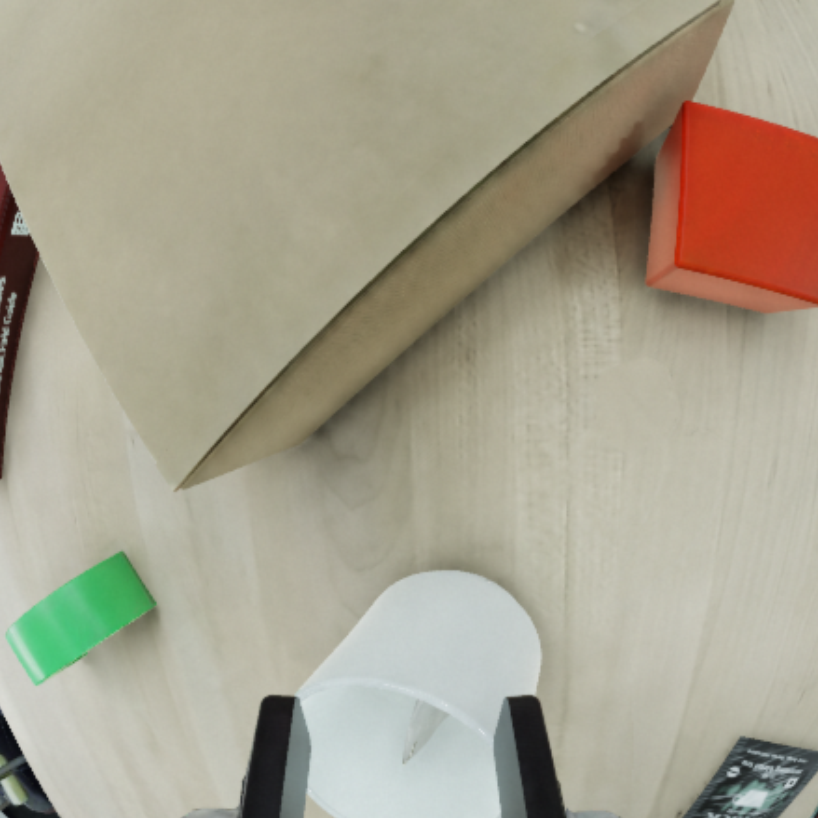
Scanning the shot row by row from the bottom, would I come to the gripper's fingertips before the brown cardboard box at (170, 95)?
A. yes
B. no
A
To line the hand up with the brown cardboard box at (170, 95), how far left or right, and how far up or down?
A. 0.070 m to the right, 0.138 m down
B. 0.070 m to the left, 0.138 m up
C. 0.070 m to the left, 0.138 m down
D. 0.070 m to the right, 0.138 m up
B
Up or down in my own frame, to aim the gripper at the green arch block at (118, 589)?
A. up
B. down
B
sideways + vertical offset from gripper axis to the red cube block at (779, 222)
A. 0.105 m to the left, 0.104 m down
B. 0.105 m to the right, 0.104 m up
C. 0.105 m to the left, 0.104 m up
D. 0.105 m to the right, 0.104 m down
B
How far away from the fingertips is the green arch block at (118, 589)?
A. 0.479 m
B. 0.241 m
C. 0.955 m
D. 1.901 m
B
